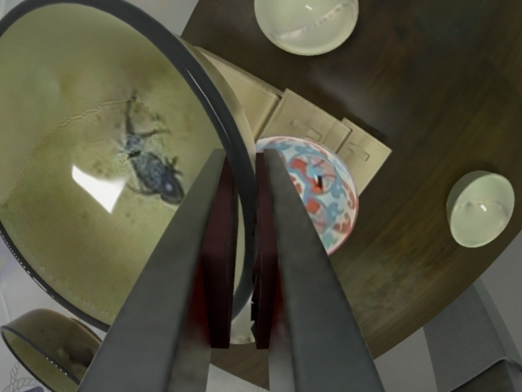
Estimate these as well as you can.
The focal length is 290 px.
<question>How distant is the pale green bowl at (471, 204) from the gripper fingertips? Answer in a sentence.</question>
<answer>The gap between the jaw tips and the pale green bowl at (471, 204) is about 415 mm.</answer>
